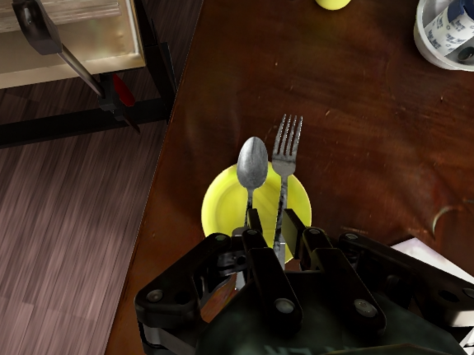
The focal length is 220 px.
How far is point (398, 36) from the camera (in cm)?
31.1
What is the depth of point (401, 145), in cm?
29.8
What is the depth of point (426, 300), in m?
0.081
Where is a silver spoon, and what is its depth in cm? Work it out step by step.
Position in the image: (254, 173)
Endpoints: (239, 181), (264, 181)
Apparent size = 264 - 239 = 25 px
Physical size ~ 2.7 cm
Depth = focal length * physical size / apparent size = 220 * 2.7 / 25 = 23.8 cm
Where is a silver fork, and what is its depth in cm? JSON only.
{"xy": [287, 166], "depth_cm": 23.8}
